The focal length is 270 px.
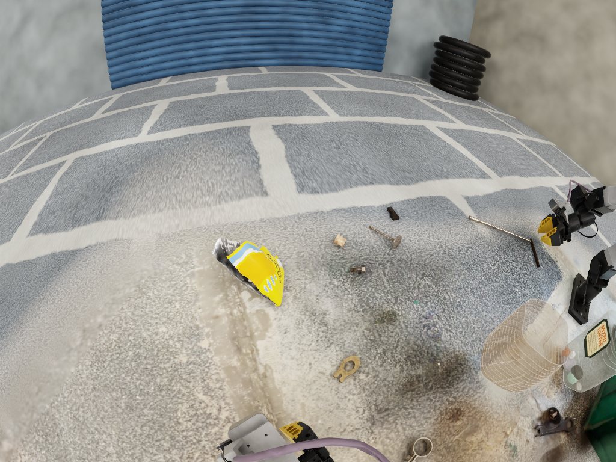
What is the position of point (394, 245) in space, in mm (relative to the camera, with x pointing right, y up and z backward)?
(195, -33, -578)

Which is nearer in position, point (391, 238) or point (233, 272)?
point (233, 272)

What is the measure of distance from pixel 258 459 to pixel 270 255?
36.3cm

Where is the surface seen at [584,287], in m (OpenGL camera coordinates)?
(0.771, -0.157, -0.444)

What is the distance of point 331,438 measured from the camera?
0.153 m

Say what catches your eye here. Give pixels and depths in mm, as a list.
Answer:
- torn yellow packet (270, 281): 441 mm
- long metal rod (536, 258): 583 mm

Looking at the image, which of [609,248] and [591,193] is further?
[591,193]

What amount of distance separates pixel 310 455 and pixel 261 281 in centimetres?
28.3

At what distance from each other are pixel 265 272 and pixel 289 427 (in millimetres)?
245

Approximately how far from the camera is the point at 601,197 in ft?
1.338

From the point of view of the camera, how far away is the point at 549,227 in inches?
23.41

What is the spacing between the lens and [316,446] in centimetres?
14.6

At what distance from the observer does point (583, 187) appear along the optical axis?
52.1 cm

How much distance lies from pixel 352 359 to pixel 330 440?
0.838 ft

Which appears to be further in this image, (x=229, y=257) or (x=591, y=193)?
(x=591, y=193)

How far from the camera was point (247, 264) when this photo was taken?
0.418 m

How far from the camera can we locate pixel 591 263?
1.386 feet

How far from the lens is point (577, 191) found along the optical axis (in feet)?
1.721
